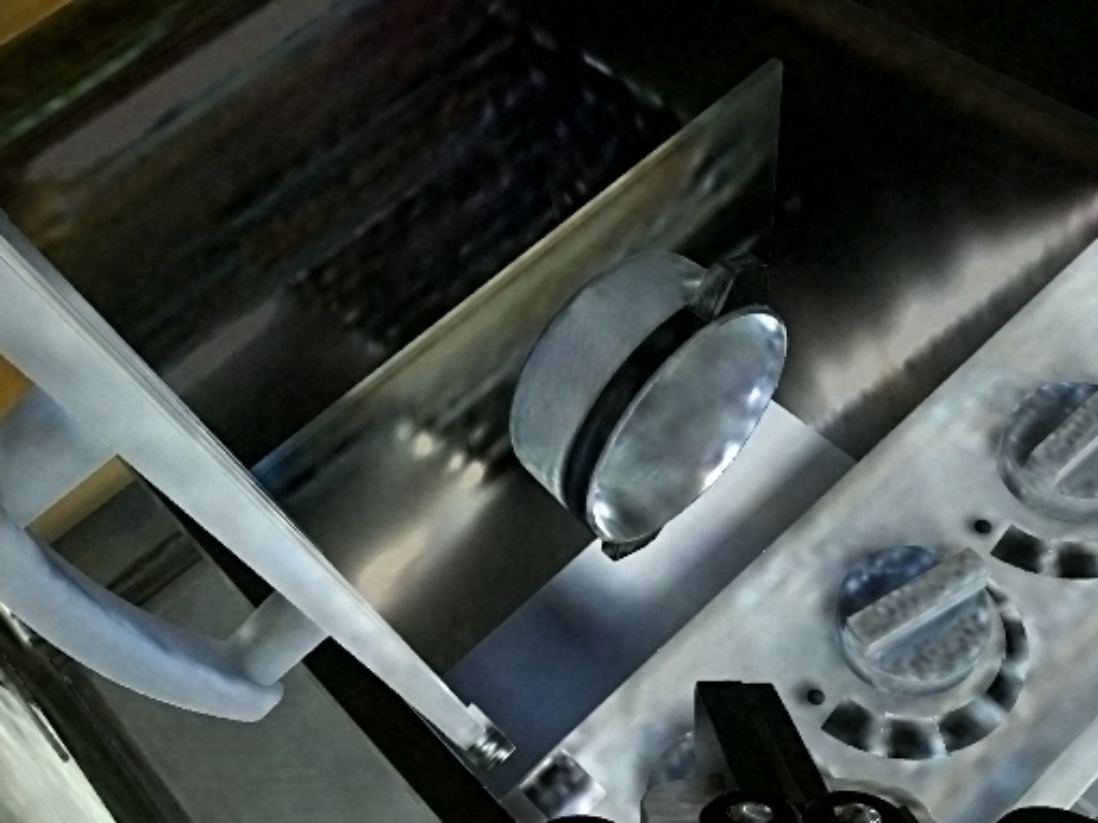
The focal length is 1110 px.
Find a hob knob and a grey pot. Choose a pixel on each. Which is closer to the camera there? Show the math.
Hob knob: at (897, 613), depth ~ 28.1 cm
Grey pot: at (604, 385), depth ~ 43.6 cm
Comparison: 28.1 < 43.6
Answer: hob knob
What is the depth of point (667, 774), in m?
0.280
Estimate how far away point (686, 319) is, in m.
0.435
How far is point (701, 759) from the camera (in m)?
0.164
